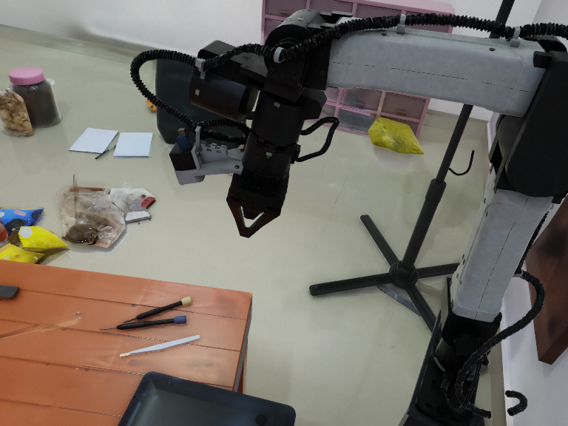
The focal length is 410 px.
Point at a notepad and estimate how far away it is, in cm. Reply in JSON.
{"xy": [127, 148], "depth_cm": 188.2}
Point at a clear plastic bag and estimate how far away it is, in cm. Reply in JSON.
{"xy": [93, 200], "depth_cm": 153.8}
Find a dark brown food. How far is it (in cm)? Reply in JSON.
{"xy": [78, 236], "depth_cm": 135.6}
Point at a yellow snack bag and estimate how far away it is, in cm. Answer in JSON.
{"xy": [48, 241], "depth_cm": 131.5}
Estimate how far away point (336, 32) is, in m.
0.35
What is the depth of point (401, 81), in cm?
37.8
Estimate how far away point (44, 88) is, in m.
1.89
